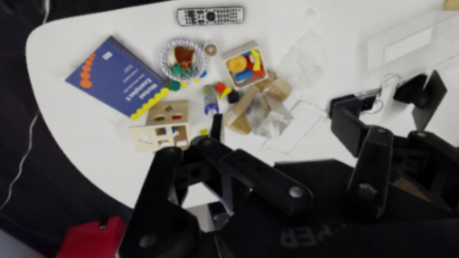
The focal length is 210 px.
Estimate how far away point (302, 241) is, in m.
0.063
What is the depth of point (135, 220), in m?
0.070
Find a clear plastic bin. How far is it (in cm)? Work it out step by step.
Pixel: (395, 52)
Opposite edges: (412, 21), (432, 67)
Span in pixels = sqrt((432 - 412)^2 + (67 - 21)^2) = 50 px
Real span: about 20.7 cm
Depth = focal length * real span / span in pixels = 210 * 20.7 / 50 = 86.9 cm
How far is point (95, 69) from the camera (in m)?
0.624
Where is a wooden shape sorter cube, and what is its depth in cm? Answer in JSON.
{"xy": [154, 136], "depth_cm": 71.5}
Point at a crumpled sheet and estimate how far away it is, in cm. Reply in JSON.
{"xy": [294, 69], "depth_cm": 83.6}
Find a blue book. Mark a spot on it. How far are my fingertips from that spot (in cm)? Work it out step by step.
Where the fingertips would meet: pixel (275, 114), depth: about 17.3 cm
Blue book: pixel (113, 85), depth: about 66.6 cm
Forward = object depth - fingertip depth = 66.6 - 17.3 = 49.3 cm
Right of the fingertips: about -44.6 cm
Down from the fingertips: about -6.2 cm
Straight-line distance = sqrt(forward^2 + right^2 + down^2) = sqrt(49.3^2 + (-44.6)^2 + (-6.2)^2) = 66.8 cm
